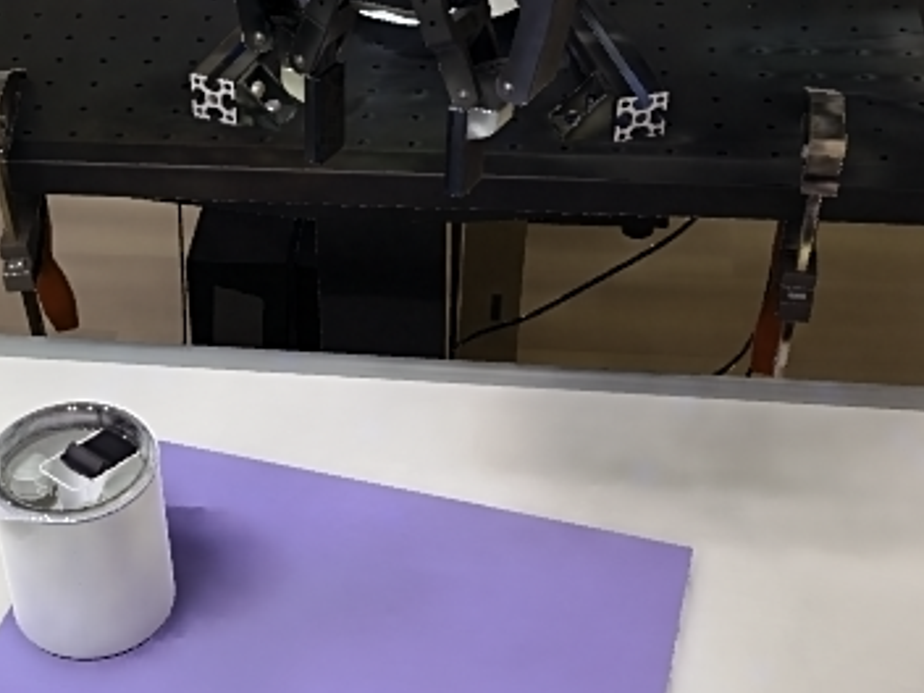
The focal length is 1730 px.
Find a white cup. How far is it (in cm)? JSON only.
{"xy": [87, 615], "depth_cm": 84.6}
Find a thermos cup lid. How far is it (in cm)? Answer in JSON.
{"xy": [48, 450], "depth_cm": 85.3}
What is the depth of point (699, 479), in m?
0.940
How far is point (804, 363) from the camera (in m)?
2.097
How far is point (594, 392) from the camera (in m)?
1.001
